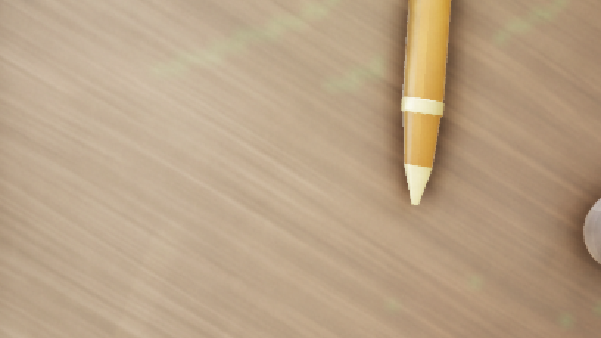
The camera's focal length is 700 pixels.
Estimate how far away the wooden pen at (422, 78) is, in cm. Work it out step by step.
Real span ≈ 1.7 cm
Opposite edges: (403, 78), (444, 80)
Span in pixels = √((444 − 403)² + (80 − 78)²) = 41 px
Distance from the camera = focal length × real span ÷ span in pixels = 700 × 1.7 ÷ 41 = 29.0 cm
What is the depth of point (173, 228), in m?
0.310
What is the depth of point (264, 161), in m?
0.305
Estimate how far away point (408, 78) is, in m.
0.289
